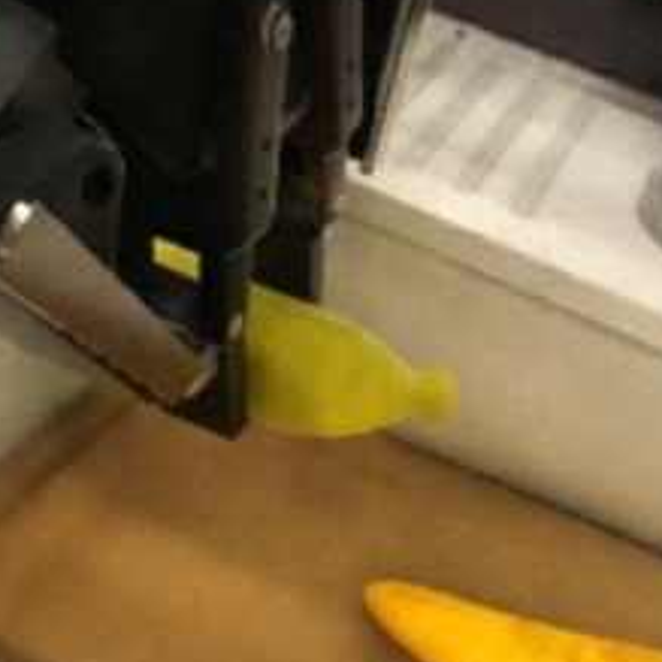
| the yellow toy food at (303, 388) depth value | 18.1 cm |
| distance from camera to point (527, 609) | 22.9 cm |
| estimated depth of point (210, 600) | 22.5 cm |
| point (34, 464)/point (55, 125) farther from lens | point (34, 464) |
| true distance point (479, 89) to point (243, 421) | 15.5 cm |
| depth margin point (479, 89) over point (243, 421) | 8.5 cm |
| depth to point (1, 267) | 9.0 cm |
